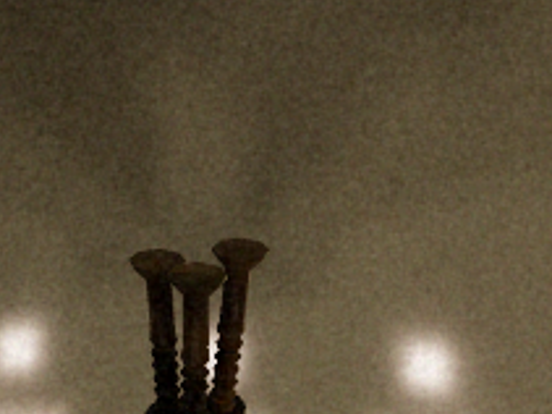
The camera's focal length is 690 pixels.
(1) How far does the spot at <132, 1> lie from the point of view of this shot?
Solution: The distance from the camera to the spot at <132, 1> is 13.1 centimetres.
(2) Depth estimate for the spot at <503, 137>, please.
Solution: The depth of the spot at <503, 137> is 14.6 centimetres.
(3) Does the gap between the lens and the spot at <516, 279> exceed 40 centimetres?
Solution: No
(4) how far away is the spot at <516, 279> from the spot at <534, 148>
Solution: The estimated distance from the spot at <516, 279> to the spot at <534, 148> is 2.9 centimetres.
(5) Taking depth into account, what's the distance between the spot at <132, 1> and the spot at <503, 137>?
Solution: The Euclidean distance from the spot at <132, 1> to the spot at <503, 137> measures 7.6 centimetres.
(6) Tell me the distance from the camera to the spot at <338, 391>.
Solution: Along the camera's viewing axis, the spot at <338, 391> is 16.3 centimetres out.
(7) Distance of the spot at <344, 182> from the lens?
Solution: The depth at the spot at <344, 182> is 14.6 centimetres.
